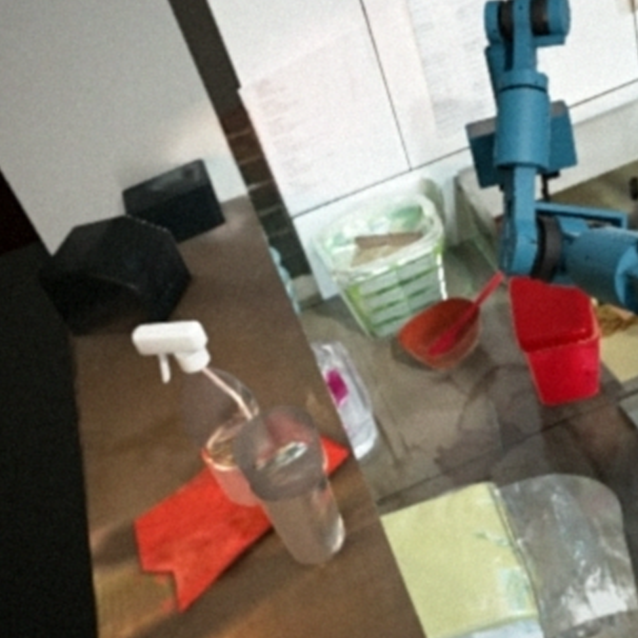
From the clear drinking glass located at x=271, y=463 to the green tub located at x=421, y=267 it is 703 mm.
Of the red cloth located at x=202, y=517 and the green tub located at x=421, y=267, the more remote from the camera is the green tub.
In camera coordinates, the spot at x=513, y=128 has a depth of 1175 mm.
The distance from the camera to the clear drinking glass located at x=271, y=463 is 1014 mm.
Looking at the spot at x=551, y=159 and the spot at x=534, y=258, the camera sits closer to the spot at x=534, y=258.
